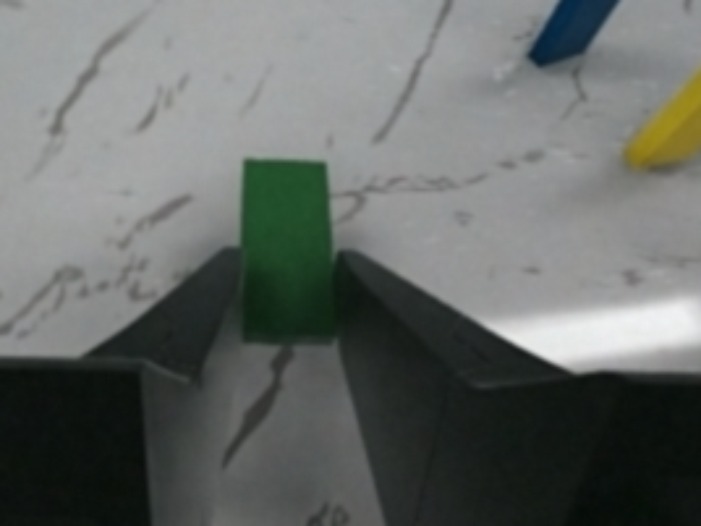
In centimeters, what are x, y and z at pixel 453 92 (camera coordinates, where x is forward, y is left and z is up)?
(18.7, -2.9, 5.5)

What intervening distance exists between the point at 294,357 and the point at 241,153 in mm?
63

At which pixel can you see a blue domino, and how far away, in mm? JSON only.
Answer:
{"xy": [587, 17], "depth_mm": 186}

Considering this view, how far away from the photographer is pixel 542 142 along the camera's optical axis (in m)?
0.183

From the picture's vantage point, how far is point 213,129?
161mm

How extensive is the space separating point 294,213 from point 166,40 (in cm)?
9.7

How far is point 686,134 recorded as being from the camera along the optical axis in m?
0.174

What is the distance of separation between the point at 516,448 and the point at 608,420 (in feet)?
0.041

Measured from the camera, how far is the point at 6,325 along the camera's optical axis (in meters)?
0.120

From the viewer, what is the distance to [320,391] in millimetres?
130

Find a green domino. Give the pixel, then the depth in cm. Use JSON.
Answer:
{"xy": [281, 268], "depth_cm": 11.5}

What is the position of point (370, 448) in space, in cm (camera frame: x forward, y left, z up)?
(9.3, -0.1, -2.9)

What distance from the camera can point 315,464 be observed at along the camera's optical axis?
0.122 meters

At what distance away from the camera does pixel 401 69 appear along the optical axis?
188 mm

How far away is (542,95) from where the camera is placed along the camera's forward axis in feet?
0.634
